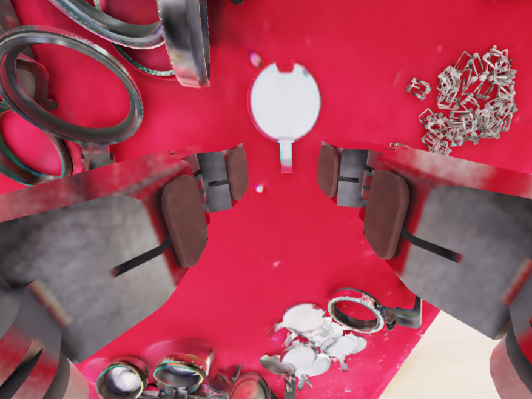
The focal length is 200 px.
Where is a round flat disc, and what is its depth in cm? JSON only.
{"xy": [281, 114], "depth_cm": 16.5}
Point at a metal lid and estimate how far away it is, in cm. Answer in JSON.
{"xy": [290, 358], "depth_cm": 30.0}
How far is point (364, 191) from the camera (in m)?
0.099
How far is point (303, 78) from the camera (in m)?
0.155
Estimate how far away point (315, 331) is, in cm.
29.1
